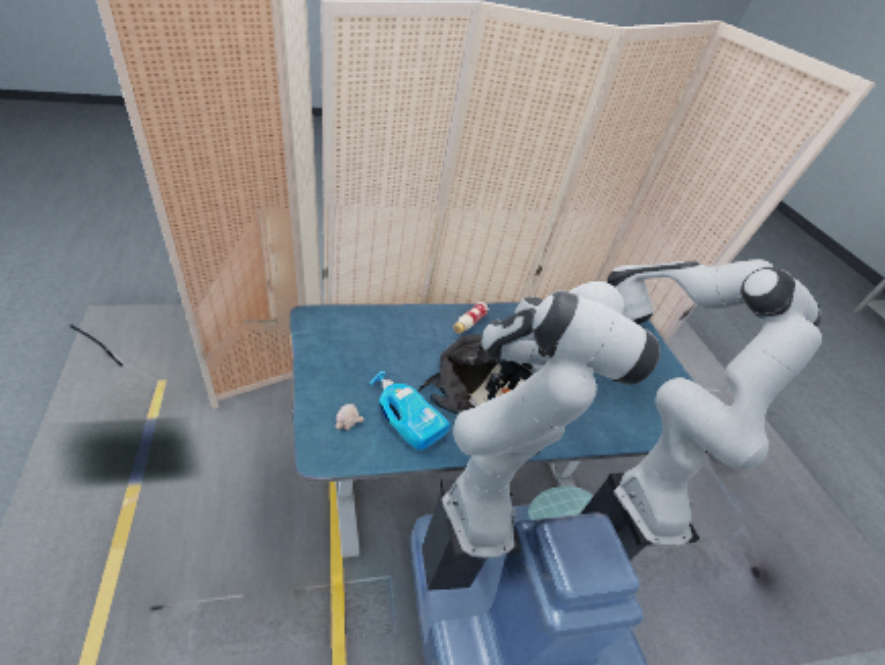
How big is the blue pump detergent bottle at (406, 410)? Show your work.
Actual size ≈ 22.5 cm
Opposite edges: (385, 389), (436, 440)
Size in the image = sqrt((436 - 385)^2 + (440 - 389)^2) = 72 px
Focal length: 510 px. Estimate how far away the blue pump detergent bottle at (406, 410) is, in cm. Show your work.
Depth = focal length * actual size / size in the image = 510 * 22.5 / 72 = 159.4 cm
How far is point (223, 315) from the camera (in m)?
2.094
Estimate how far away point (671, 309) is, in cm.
193.9
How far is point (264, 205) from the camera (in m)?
1.883
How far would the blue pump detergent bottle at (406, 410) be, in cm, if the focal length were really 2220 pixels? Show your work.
Depth = focal length * actual size / size in the image = 2220 * 22.5 / 72 = 693.8 cm
